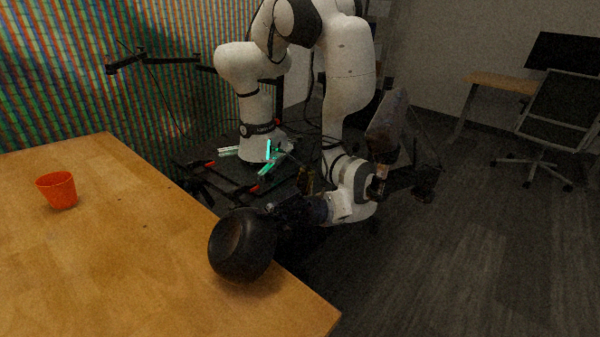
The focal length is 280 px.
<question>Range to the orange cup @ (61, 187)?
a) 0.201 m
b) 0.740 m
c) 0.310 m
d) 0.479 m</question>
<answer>b)</answer>
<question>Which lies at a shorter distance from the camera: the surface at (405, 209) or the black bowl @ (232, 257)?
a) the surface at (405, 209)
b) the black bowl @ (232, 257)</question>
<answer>b)</answer>
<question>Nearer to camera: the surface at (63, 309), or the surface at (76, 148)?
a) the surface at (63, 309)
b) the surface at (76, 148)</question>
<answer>a)</answer>
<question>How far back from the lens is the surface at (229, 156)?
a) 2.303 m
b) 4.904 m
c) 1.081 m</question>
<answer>c)</answer>
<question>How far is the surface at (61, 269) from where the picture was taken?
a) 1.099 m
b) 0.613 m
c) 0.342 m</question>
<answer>b)</answer>
